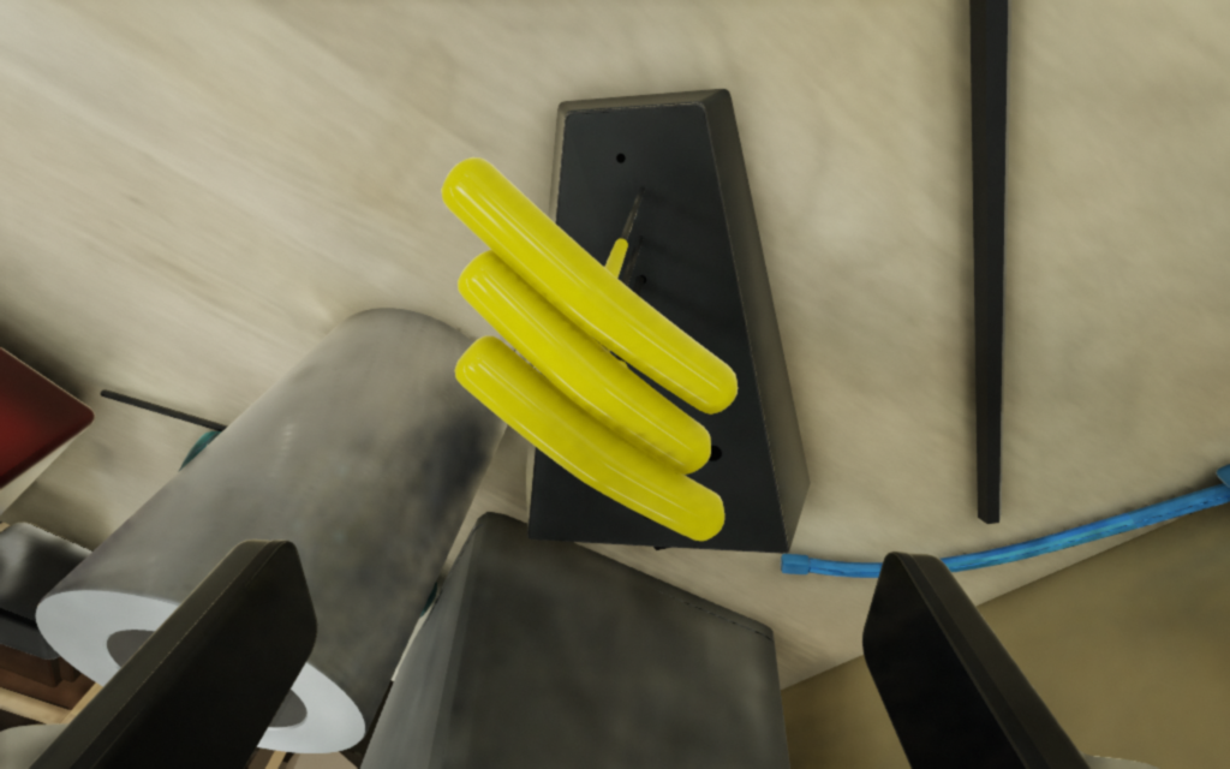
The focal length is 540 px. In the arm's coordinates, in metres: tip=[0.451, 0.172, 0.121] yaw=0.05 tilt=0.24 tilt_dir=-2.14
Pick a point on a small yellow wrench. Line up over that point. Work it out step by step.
Small yellow wrench: pixel (637, 486)
Where the gripper would land: (616, 405)
Gap right in the picture: about 0.006 m
Gap up in the picture: about -0.018 m
Picture right, in the arm's axes = (cos(yaw), sin(yaw)) = (cos(0.05), sin(0.05)) = (0.999, 0.050)
Picture up, in the arm's axes = (-sin(yaw), cos(yaw)) = (-0.050, 0.999)
Move = gap right * picture right + gap up * picture up = 0.006 * (0.999, 0.050) + (-0.018) * (-0.050, 0.999) = (0.007, -0.018) m
Target = tip + move = (0.451, 0.172) + (0.007, -0.018) = (0.458, 0.154) m
Length of the move = sqrt(0.007^2 + (-0.018)^2) = 0.019 m
Lined up before moving (within 0.02 m)? 0.019 < 0.02, so yes
